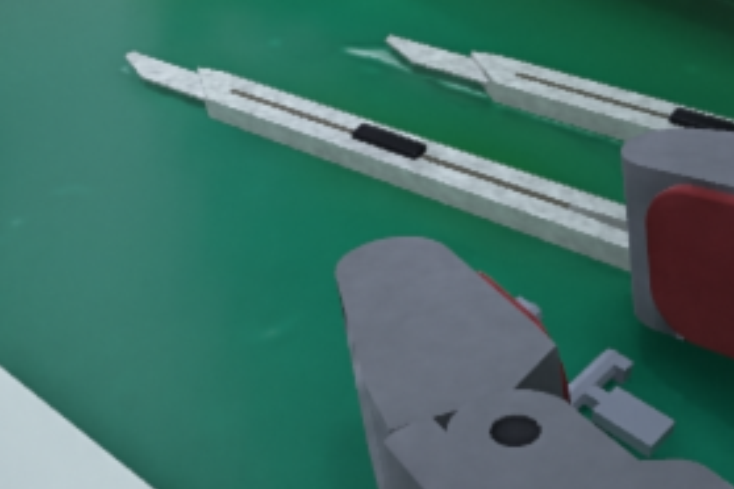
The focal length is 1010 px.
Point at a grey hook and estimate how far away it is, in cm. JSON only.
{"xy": [651, 435], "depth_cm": 18.3}
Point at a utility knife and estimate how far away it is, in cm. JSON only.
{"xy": [364, 148], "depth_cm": 26.1}
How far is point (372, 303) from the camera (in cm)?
15.4
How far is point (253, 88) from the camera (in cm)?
29.1
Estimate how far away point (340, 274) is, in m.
0.165
